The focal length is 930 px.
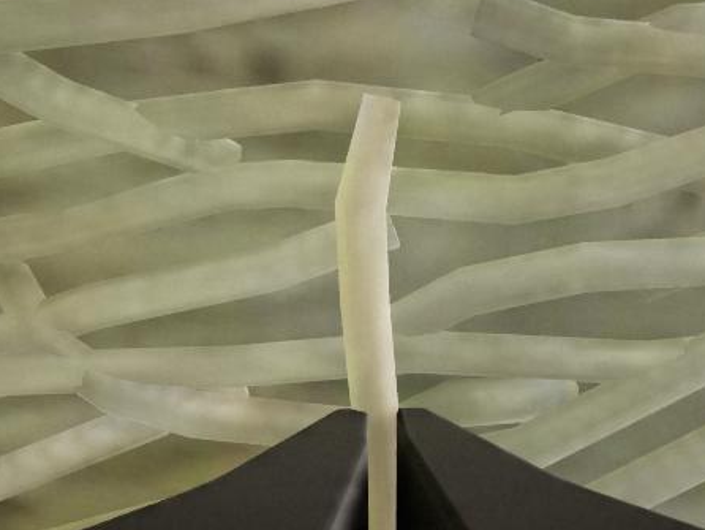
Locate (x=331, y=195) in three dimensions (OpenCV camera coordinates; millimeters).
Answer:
(-2, -6, 85)

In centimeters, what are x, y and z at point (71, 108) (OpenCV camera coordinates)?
(-2.5, -1.4, 8.3)

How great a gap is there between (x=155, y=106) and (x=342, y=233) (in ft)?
0.085

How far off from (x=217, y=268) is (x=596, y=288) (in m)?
0.035

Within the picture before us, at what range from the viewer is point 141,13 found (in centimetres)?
7.4

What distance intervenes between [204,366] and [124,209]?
1.7 cm

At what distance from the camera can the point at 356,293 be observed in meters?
0.071

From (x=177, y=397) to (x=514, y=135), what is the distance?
3.9 centimetres

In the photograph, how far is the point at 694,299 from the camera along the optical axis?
8.9cm

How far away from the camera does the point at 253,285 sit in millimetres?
89

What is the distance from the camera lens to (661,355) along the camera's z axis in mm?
84

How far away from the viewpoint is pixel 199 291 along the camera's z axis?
8.9 centimetres

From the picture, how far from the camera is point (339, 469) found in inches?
1.95

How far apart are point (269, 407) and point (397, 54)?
34 mm

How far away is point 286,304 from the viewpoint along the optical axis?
3.61 inches

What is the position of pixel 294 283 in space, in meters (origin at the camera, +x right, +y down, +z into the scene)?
(-0.006, 0.002, 0.091)

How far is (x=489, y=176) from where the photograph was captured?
84 mm
